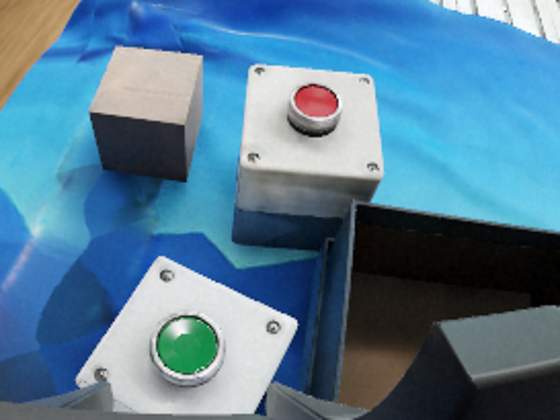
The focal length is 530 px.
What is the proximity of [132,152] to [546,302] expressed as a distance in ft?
0.903

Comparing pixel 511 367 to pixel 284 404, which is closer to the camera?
pixel 511 367

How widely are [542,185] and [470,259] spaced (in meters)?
0.136

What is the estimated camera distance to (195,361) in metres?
0.196

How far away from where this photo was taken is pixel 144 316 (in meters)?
0.214

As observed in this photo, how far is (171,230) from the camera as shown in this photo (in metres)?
0.319

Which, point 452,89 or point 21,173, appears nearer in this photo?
point 21,173

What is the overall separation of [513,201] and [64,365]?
318mm

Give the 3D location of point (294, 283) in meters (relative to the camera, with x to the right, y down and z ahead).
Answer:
(0.009, 0.044, 0.312)

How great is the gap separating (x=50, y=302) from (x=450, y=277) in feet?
0.779

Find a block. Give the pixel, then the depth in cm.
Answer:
(165, 130), 29.3 cm

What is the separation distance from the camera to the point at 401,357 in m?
0.289

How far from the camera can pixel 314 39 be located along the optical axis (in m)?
0.416

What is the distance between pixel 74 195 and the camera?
32.2 centimetres

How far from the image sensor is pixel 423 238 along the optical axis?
27.4 centimetres

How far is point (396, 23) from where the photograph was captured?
45.0cm

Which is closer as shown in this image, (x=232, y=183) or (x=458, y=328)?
(x=458, y=328)

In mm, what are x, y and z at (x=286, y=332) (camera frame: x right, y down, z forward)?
(3, 52, 219)
